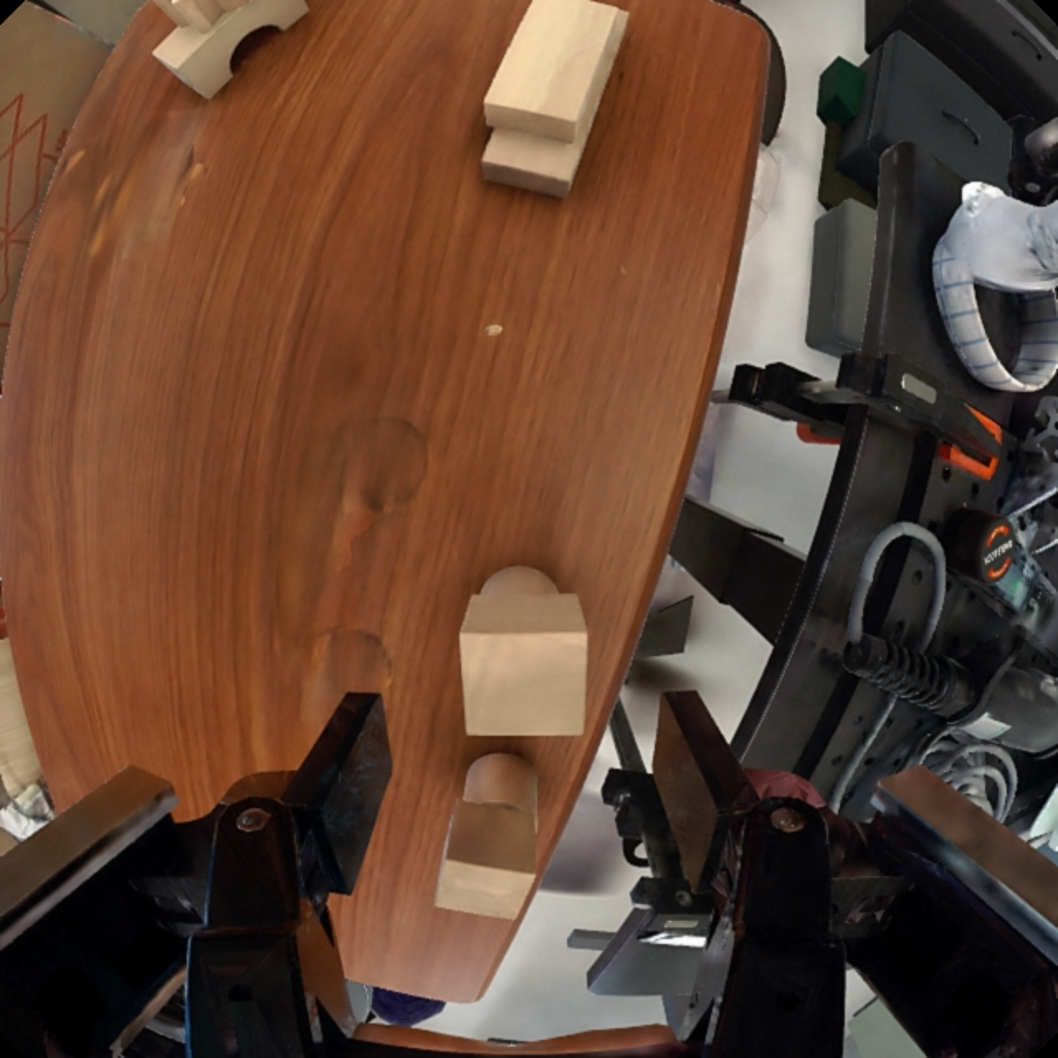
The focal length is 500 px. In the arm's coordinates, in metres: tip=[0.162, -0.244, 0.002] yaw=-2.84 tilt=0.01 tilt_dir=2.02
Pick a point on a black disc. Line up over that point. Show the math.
Black disc: pixel (987, 576)
Going straight down, the gripper lands at: (522, 690)
Offset right in the image ≈ 0.207 m
Offset up in the image ≈ 0.010 m
Image right, in the arm's axes = (cos(yaw), sin(yaw)) = (cos(-2.84), sin(-2.84)) = (-0.955, -0.297)
Image up, in the arm's axes = (-sin(yaw), cos(yaw)) = (0.297, -0.955)
Move = offset right · image right + offset up · image up = 0.207 · (-0.955, -0.297) + 0.010 · (0.297, -0.955) = (-0.195, -0.071) m
Goal = tip + move = (0.162, -0.244) + (-0.195, -0.071) = (-0.033, -0.315) m
Length of the move = √((-0.195)² + (-0.071)²) = 0.208 m
Lined up already (within 0.02 m)? 0.208 ≥ 0.02, so no
